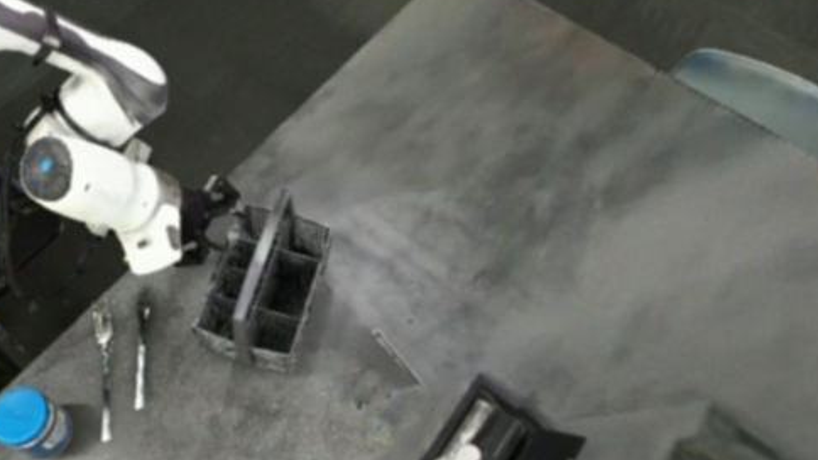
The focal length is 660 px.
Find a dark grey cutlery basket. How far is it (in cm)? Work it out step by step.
Pixel: (278, 257)
Edges: (236, 361), (295, 213)
Size in pixels = √((295 − 236)² + (361 − 213)²) = 159 px
Actual size ≈ 24.5 cm
Distance = focal length × actual size ÷ size in pixels = 660 × 24.5 ÷ 159 = 101.7 cm
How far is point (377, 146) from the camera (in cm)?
126.5
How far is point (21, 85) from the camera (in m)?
2.50
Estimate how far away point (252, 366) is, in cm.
103.8
